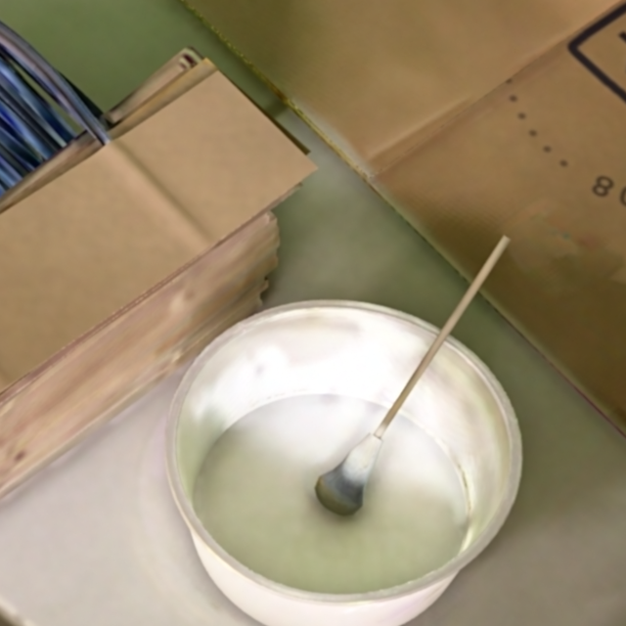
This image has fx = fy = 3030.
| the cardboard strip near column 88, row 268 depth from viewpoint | 876 millimetres |
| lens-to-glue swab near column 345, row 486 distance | 929 millimetres |
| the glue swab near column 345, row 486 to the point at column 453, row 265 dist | 105 millimetres |
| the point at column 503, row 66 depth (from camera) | 1047 millimetres |
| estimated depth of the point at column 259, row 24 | 1047 millimetres |
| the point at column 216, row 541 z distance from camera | 924 millimetres |
